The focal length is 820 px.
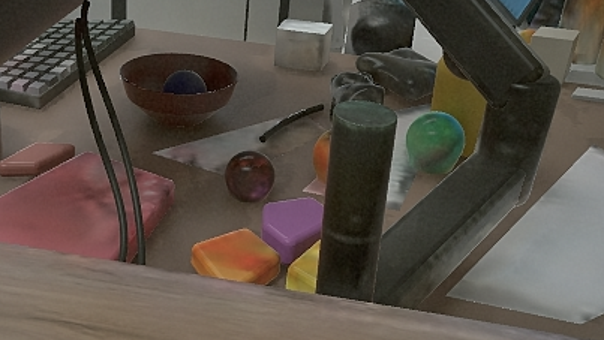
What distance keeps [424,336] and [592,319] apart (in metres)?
0.287

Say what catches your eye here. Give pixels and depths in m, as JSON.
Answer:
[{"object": "reddish-brown bowl", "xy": [152, 78], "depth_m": 0.916}, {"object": "green ball", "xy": [426, 141], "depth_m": 0.810}]

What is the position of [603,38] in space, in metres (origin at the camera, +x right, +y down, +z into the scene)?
(0.415, -0.182, 1.179)

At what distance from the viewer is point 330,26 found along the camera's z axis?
107.7 centimetres

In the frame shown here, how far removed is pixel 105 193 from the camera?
26.52 inches

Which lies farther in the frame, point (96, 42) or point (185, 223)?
point (96, 42)

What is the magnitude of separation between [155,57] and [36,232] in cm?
35.5

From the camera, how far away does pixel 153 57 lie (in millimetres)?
915

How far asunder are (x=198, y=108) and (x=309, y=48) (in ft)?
0.864

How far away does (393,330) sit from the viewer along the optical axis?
396 mm

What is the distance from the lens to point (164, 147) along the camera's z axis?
0.821m

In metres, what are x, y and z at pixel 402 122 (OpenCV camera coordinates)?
(0.113, -0.054, 0.942)

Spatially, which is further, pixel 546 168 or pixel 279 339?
pixel 546 168

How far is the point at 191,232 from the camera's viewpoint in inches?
26.76

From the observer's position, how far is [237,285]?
0.415 meters

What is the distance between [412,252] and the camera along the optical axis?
556 millimetres

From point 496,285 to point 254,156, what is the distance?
0.232 m

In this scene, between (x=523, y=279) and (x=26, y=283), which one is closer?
(x=26, y=283)
